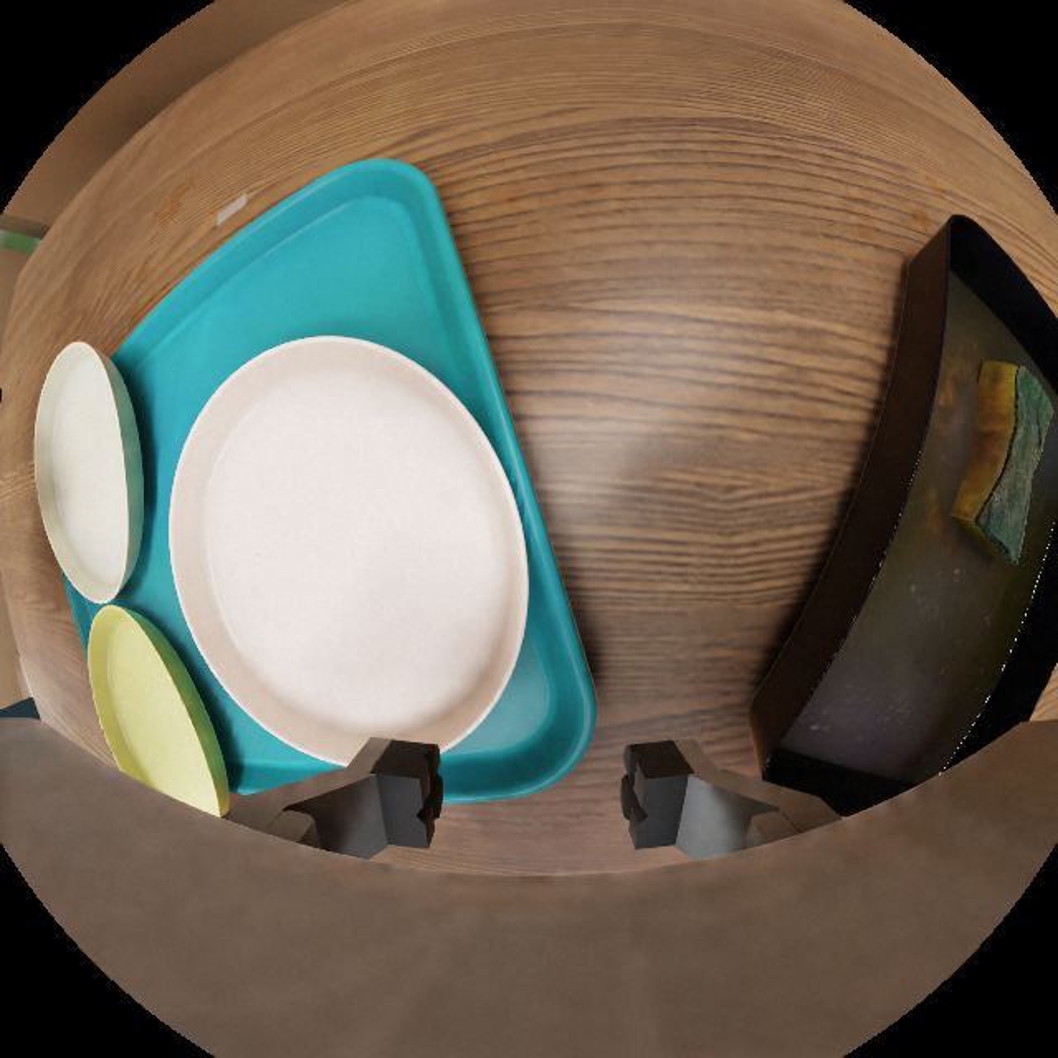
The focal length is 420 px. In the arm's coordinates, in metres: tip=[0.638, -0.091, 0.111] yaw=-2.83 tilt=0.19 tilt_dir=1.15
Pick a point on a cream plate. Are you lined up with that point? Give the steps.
Cream plate: at (96, 438)
Spot straight below the gripper: (556, 649)
Gap right in the image ~ -0.310 m
Gap up in the image ~ 0.100 m
Image right, in the arm's axes = (cos(yaw), sin(yaw)) = (cos(-2.83), sin(-2.83)) = (-0.952, -0.307)
Image up, in the arm's axes = (-sin(yaw), cos(yaw)) = (0.307, -0.952)
Move = gap right * image right + gap up * image up = -0.310 * (-0.952, -0.307) + 0.100 * (0.307, -0.952) = (0.326, 0.000) m
Target = tip + move = (0.638, -0.091) + (0.326, 0.000) = (0.964, -0.091) m
Length of the move = sqrt(0.326**2 + 0.000**2) = 0.326 m
Lined up (within 0.02 m)? 0.326 >= 0.02, so no
